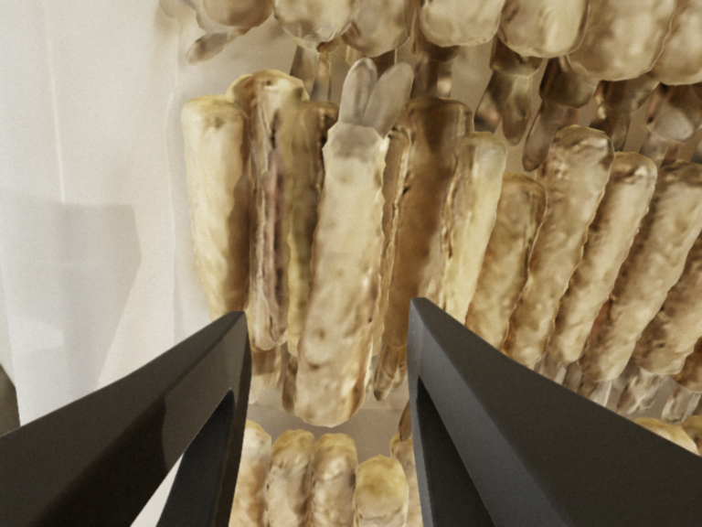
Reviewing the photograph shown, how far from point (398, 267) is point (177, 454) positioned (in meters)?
0.103

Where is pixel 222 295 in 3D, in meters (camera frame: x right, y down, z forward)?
(-0.037, 0.009, 0.150)

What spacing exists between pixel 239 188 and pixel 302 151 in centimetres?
1.9

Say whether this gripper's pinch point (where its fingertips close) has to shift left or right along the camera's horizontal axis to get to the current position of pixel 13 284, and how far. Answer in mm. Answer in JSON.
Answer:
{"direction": "left", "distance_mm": 56}

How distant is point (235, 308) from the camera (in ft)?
0.503

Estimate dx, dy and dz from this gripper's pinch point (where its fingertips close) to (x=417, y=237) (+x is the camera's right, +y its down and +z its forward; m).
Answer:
(0.023, -0.020, 0.053)

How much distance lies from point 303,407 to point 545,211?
0.088m

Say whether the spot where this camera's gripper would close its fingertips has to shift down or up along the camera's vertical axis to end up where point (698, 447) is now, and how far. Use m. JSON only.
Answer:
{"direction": "down", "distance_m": 0.051}

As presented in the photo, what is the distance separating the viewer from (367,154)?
12.3cm

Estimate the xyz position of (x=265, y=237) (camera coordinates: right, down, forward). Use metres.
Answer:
(-0.024, -0.007, 0.144)

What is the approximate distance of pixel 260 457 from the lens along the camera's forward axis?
0.170 meters

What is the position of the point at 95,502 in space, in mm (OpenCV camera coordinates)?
(-21, 20, 43)

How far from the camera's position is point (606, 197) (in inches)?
5.93

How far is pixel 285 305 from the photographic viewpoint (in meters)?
0.156

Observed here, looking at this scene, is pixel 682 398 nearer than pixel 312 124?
No

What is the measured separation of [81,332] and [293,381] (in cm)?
7.8

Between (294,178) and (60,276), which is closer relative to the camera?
(60,276)

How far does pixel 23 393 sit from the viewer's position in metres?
0.100

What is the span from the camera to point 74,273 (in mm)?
95

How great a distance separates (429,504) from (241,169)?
93 millimetres

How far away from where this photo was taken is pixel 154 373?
0.063m

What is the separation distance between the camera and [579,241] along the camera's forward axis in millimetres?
151

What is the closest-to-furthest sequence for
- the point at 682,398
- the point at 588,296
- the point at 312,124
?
the point at 312,124
the point at 588,296
the point at 682,398

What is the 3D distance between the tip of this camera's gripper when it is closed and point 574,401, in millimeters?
55

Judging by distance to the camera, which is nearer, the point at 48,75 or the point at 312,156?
the point at 48,75

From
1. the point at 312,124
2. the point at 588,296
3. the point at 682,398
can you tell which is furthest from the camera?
the point at 682,398

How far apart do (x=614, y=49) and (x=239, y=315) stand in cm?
10.3
